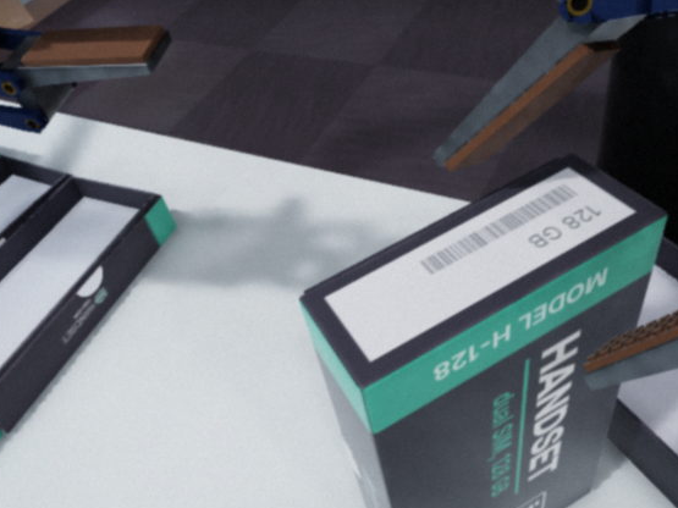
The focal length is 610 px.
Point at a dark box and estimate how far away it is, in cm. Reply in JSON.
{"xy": [396, 342], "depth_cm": 16.8}
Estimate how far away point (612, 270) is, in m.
0.18
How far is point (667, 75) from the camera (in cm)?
45.2
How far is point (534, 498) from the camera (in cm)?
27.5
